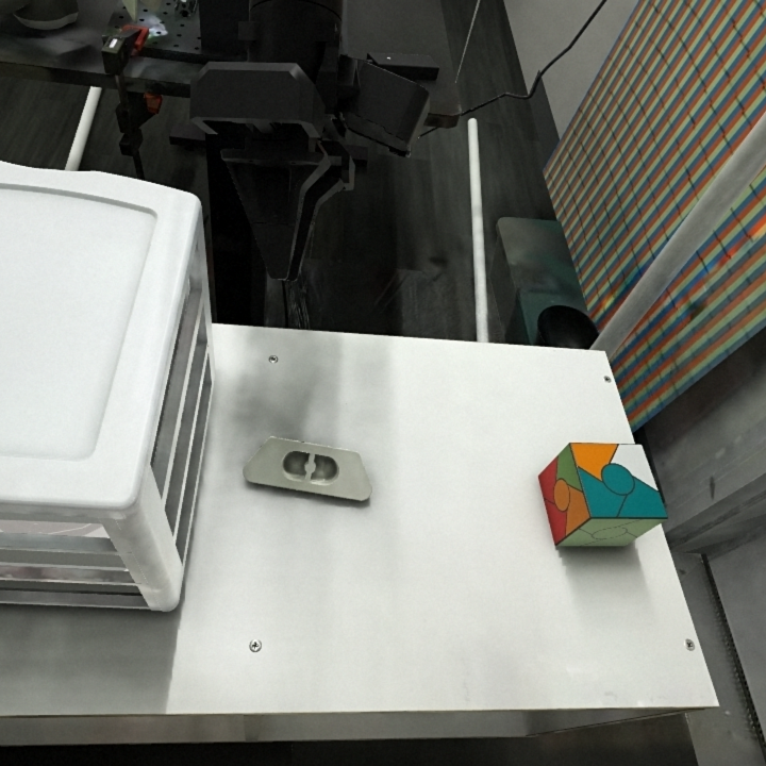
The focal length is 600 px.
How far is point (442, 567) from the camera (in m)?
0.423
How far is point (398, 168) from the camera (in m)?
1.946
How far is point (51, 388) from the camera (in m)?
0.266
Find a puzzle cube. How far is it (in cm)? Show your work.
Location: (597, 499)
Edge pixels: (545, 506), (655, 480)
Size in the image = √((655 - 545)² + (506 - 480)²) = 113 px
Real size ≈ 7.8 cm
Depth = focal length · real size / size in the image = 600 · 7.8 / 113 = 41.4 cm
